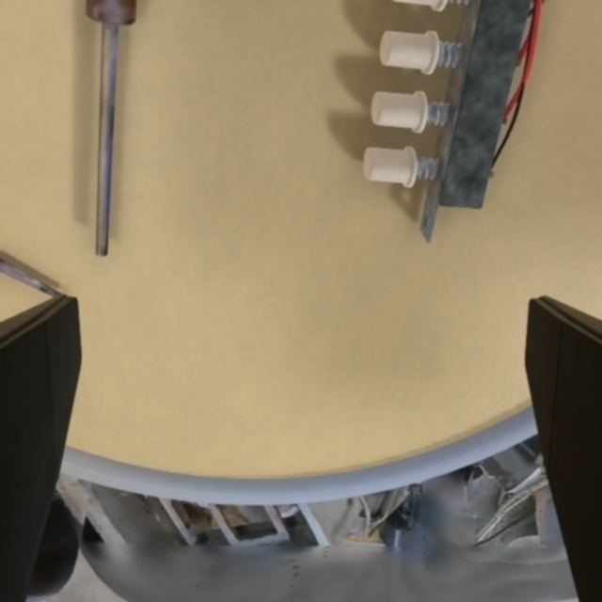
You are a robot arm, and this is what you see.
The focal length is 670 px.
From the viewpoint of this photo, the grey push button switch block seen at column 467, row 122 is 21.0cm away.
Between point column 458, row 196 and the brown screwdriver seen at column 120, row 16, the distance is 11.7cm.
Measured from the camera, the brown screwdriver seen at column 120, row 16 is 19.1cm away.
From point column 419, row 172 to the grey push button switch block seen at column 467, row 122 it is 2.3cm.
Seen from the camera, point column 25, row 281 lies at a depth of 23.9cm.
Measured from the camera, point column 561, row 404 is 9.5cm away.
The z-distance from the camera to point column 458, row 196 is 22.1cm.
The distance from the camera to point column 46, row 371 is 9.5cm.
